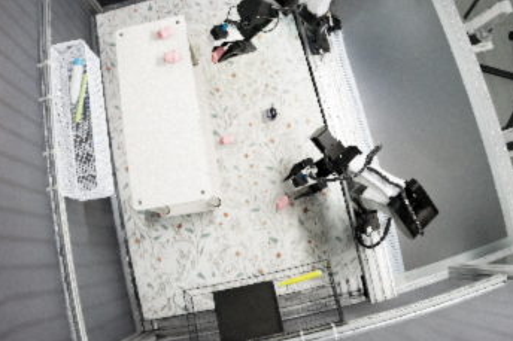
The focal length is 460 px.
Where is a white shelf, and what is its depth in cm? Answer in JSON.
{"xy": [182, 163], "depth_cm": 110.3}
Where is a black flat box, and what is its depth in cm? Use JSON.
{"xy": [246, 306], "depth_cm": 106.0}
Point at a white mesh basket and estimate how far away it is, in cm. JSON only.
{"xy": [91, 61], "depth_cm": 112.9}
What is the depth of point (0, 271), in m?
0.701
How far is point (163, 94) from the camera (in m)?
1.155
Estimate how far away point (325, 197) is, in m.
1.394
